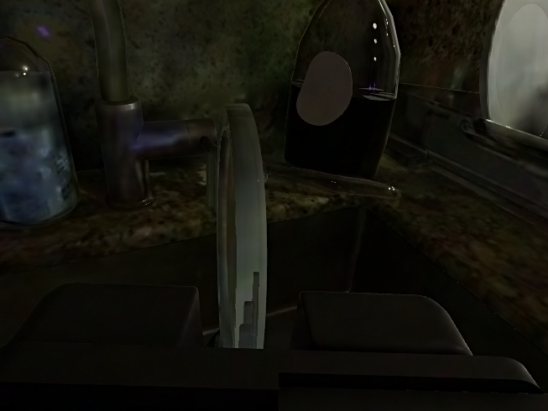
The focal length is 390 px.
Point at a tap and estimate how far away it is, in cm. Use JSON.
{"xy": [126, 164], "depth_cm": 37.5}
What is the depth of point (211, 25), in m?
0.450
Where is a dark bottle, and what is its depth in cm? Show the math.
Position in the image: (343, 140)
Edges: (293, 67), (398, 82)
Span in pixels = √((398 - 293)² + (82 - 67)²) = 106 px
Actual span ≈ 11.7 cm
Depth = focal length · actual span / span in pixels = 390 · 11.7 / 106 = 43.0 cm
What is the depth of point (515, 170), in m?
0.391
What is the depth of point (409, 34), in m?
0.571
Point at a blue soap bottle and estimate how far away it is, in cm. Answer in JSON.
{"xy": [17, 97], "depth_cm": 30.9}
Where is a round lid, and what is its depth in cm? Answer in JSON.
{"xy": [242, 218], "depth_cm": 15.3}
